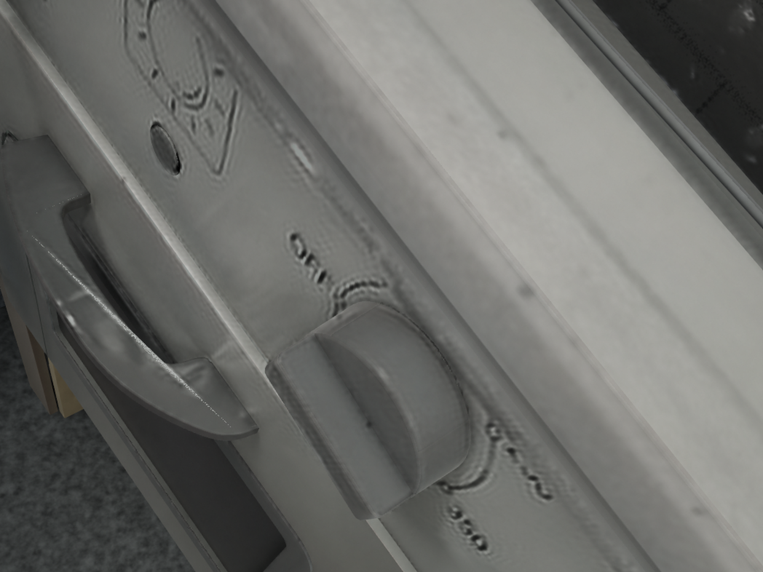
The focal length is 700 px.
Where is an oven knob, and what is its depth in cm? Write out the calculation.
Location: (346, 413)
Edge pixels: (326, 322), (429, 485)
Apparent span = √((429 − 326)² + (485 − 322)²) = 193 px
Real span ≈ 3.9 cm
Depth = focal length × real span / apparent span = 700 × 3.9 / 193 = 14.1 cm
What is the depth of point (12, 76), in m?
0.238
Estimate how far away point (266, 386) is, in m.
0.204
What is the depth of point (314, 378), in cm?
13.8
